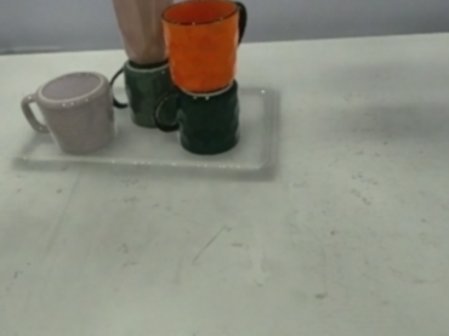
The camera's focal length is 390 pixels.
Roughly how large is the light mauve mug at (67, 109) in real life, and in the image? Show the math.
Actual size ~ 12.0 cm
Edge pixels: (61, 75), (77, 155)
Size in the image = sqrt((77 - 61)**2 + (155 - 75)**2) = 82 px
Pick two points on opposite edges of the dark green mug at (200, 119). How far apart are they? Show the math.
Actual size ~ 12.4 cm
Edge pixels: (154, 124), (240, 115)
Size in the image = sqrt((240 - 154)**2 + (124 - 115)**2) = 86 px
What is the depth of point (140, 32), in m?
0.522
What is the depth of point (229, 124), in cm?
51.5
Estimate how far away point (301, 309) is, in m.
0.356
